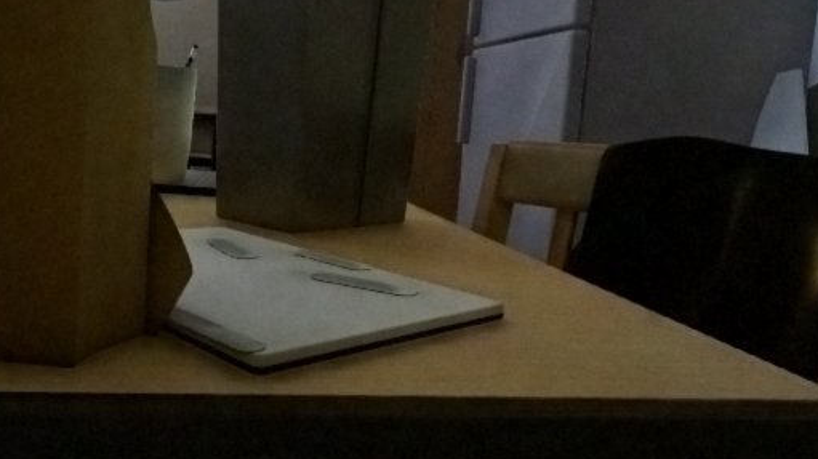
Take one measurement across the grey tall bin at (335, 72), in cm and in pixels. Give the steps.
Actual span: about 23.2 cm
Edge pixels: (217, 34), (430, 31)
Span in pixels = sqrt((430 - 217)^2 + (34 - 31)^2) = 213 px
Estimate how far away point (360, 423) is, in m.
0.292
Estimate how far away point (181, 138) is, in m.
0.957
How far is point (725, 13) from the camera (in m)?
1.987
